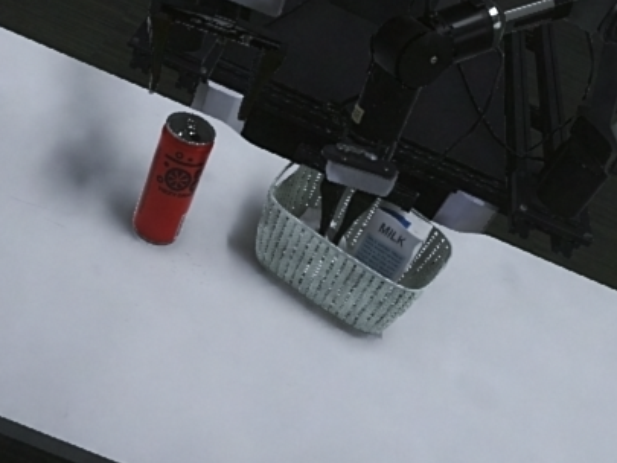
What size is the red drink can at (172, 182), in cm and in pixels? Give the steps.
True span ~ 15.1 cm
Edges: (152, 243), (195, 114)
Span in pixels = sqrt((195 - 152)**2 + (243 - 114)**2) = 136 px
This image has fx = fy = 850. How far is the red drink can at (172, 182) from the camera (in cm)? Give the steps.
Distance from the camera = focal length * true span / span in pixels = 850 * 15.1 / 136 = 94.4 cm
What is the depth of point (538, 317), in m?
1.124
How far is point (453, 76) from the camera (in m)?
1.560
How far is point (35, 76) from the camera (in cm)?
111.7
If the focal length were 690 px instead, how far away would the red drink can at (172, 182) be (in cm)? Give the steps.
Distance from the camera = focal length * true span / span in pixels = 690 * 15.1 / 136 = 76.6 cm
